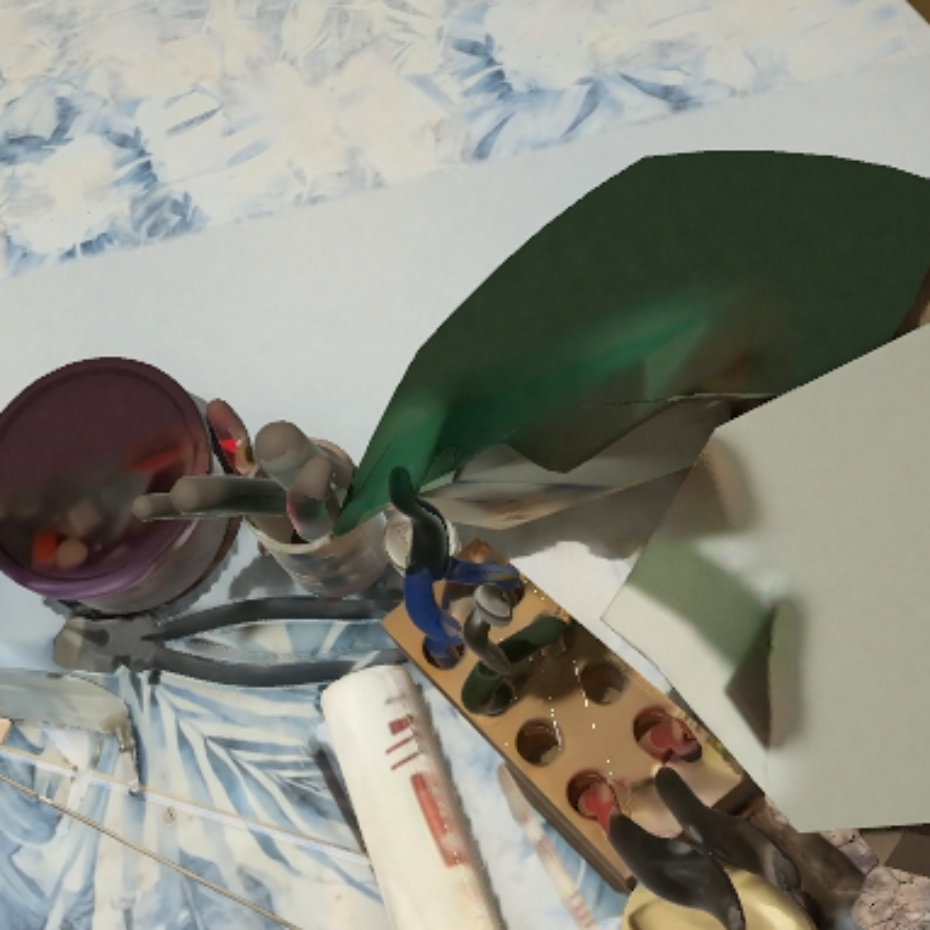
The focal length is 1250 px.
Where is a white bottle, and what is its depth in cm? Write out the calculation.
Pixel: (445, 868)
Edges: (366, 845), (458, 813)
Apparent size = sqrt((458 - 366)**2 + (845 - 813)**2) = 97 px
True size ~ 5.0 cm
Distance = focal length * true size / apparent size = 1250 * 5.0 / 97 = 64.4 cm
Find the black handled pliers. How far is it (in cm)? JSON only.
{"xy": [120, 642], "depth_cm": 75.2}
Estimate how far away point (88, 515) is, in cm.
71.5
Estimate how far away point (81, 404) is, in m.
0.74
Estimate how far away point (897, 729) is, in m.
0.49
